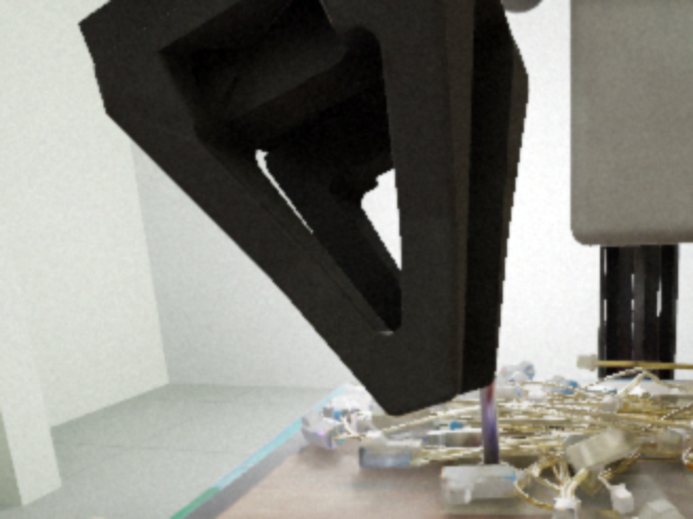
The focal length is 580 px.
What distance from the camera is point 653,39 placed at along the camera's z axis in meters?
0.571

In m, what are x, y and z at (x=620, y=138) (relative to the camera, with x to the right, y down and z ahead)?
(0.294, -0.125, 0.588)

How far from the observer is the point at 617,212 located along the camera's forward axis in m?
0.592

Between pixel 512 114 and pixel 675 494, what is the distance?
0.478ft

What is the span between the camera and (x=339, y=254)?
0.145 m

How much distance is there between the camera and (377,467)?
0.235m

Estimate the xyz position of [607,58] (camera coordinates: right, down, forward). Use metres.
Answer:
(0.276, -0.203, 0.590)

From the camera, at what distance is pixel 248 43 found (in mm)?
112

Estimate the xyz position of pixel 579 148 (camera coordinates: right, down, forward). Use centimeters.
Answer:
(25.8, -11.6, 60.8)

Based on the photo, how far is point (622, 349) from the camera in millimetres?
712

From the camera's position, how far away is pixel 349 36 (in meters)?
0.099

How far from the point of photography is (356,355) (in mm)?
107

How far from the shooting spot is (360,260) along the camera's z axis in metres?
0.142
